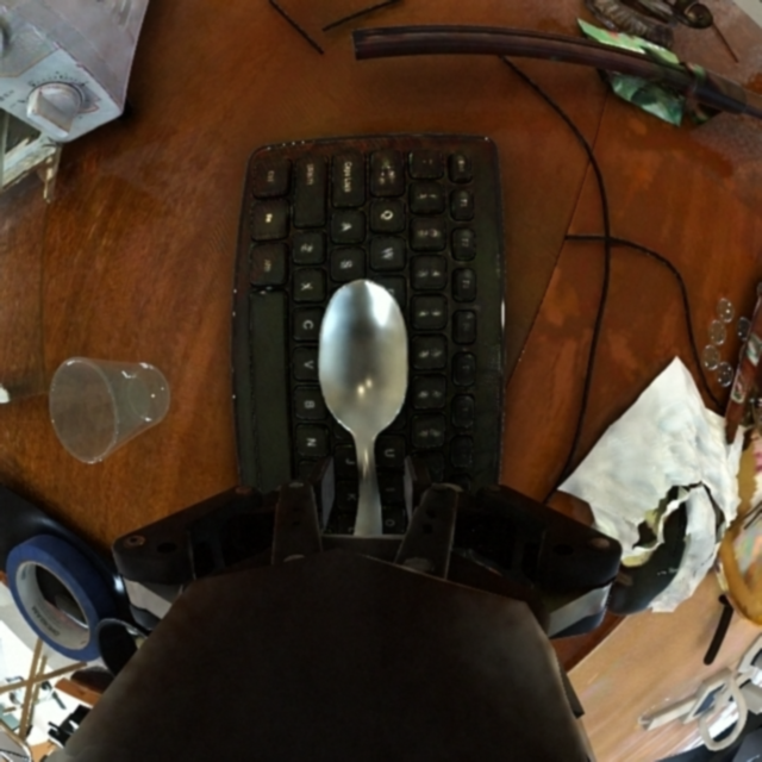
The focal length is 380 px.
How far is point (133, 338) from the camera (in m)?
0.196
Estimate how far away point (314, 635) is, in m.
0.029
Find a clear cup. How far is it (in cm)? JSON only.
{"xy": [117, 404], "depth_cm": 13.9}
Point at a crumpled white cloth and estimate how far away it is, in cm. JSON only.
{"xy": [674, 451], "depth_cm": 17.2}
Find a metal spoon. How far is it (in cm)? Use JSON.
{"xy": [351, 330], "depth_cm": 16.9}
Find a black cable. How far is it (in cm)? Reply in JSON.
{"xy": [578, 437], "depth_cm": 19.8}
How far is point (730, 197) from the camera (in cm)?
18.3
